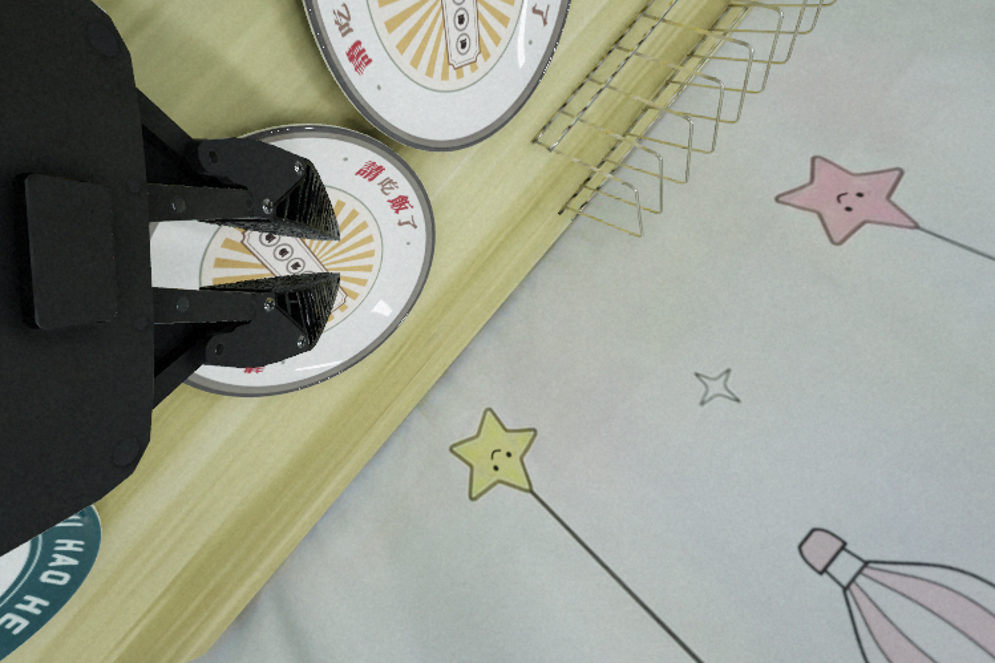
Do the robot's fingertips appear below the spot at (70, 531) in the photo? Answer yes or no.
no

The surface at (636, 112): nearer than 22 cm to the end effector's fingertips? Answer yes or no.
no

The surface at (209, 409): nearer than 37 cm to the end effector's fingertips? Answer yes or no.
yes

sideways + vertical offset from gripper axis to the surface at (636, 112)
21.7 cm right, then 15.4 cm up

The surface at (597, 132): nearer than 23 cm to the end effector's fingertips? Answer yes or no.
no

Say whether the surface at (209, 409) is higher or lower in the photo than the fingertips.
lower

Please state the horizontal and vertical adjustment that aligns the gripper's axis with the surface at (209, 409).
10.8 cm left, then 10.0 cm down

